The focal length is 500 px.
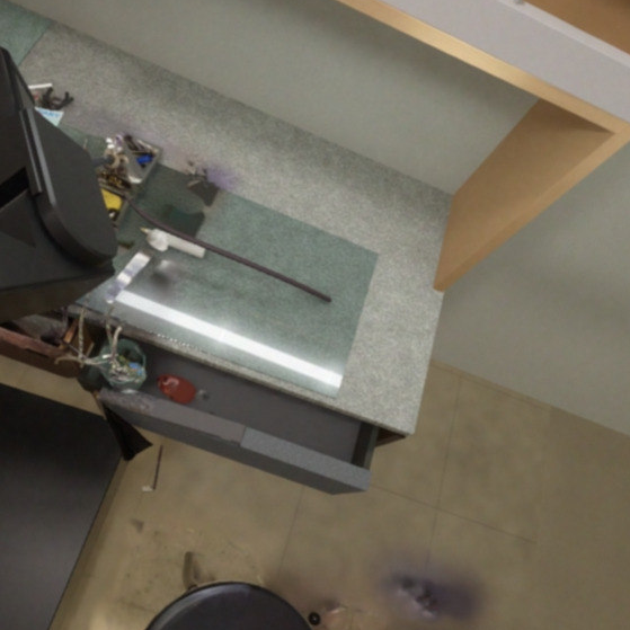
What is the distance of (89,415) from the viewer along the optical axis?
1168 millimetres

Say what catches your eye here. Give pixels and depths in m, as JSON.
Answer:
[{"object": "red container", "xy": [166, 384], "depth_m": 0.880}, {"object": "white glue tube", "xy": [163, 241], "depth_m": 0.807}, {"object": "silver foil strip", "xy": [133, 272], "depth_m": 0.781}, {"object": "round green parts tub", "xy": [125, 344], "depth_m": 0.810}]

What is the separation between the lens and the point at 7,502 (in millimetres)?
1063

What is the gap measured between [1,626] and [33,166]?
100.8 centimetres

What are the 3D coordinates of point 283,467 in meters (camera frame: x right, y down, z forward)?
(-0.055, 0.262, 0.858)

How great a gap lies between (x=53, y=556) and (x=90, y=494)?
0.453 ft

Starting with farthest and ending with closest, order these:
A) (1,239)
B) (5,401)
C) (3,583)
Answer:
(5,401) > (3,583) > (1,239)

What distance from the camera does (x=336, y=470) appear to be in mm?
822

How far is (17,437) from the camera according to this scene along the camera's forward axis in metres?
1.112

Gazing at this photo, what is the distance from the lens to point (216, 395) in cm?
91.0

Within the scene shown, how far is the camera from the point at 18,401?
3.737ft

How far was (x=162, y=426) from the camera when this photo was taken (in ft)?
2.786

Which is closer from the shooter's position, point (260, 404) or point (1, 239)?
point (1, 239)

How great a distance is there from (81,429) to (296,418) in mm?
558

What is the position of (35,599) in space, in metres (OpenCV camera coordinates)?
(-0.578, 0.587, 1.015)

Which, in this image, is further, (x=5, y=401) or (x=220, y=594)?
(x=5, y=401)

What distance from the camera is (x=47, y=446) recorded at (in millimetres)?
1122

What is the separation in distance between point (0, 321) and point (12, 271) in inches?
2.85
